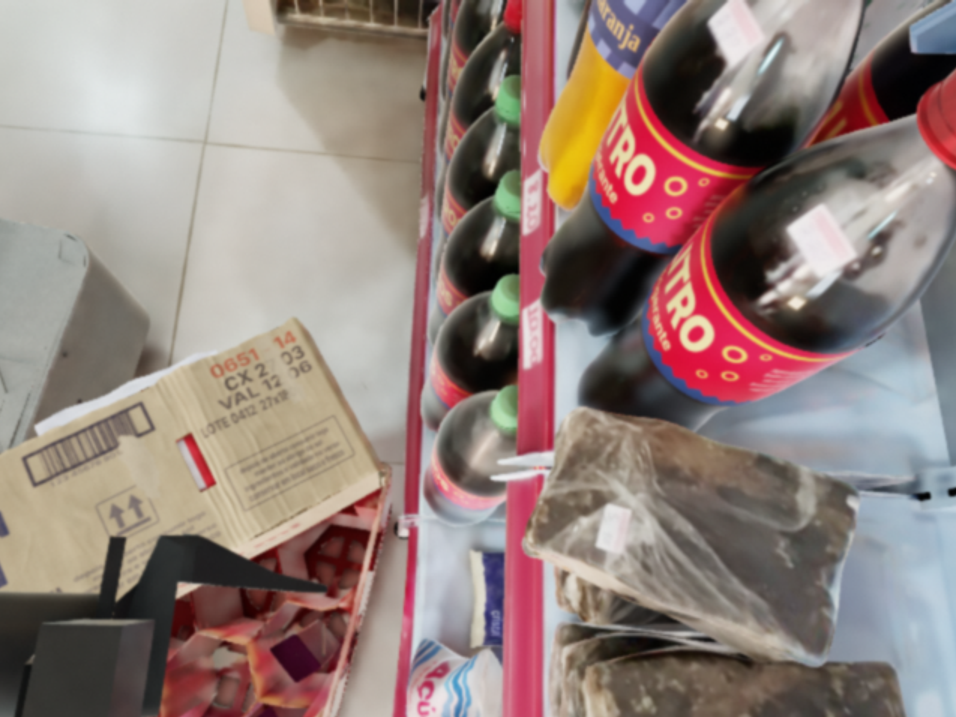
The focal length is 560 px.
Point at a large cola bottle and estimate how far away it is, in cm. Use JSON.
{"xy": [842, 245], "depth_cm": 18.2}
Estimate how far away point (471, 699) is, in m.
0.53
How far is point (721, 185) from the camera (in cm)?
24.2
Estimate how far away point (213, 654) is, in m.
0.84
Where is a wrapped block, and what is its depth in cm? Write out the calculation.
Pixel: (605, 489)
Opposite edges: (543, 486), (840, 582)
Span in pixels = √((840 - 543)² + (582 - 486)²) = 312 px
Real span ≈ 14.0 cm
Distance = focal length × real span / span in pixels = 560 × 14.0 / 312 = 25.1 cm
